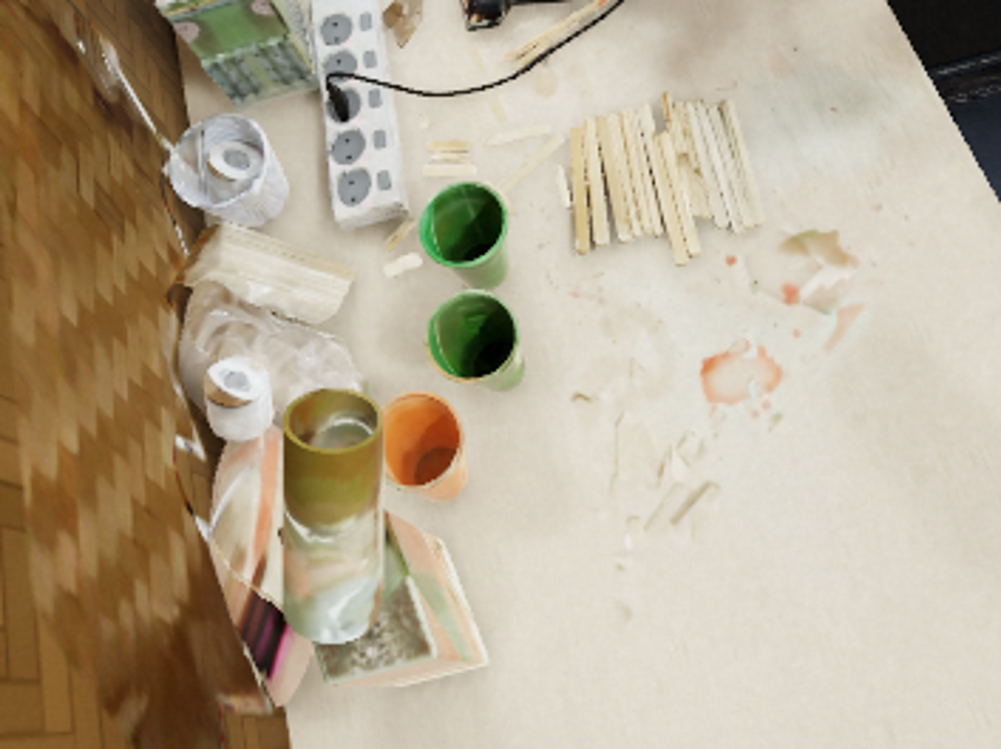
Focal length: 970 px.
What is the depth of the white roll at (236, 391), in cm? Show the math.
True span ~ 5.8 cm
Edges: (231, 357), (245, 439)
Apparent span = sqrt((245 - 231)**2 + (439 - 357)**2) = 83 px
Distance = focal length * true span / apparent span = 970 * 5.8 / 83 = 67.8 cm
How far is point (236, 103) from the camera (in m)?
0.911
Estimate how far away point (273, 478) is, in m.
0.698
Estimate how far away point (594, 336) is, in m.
0.764
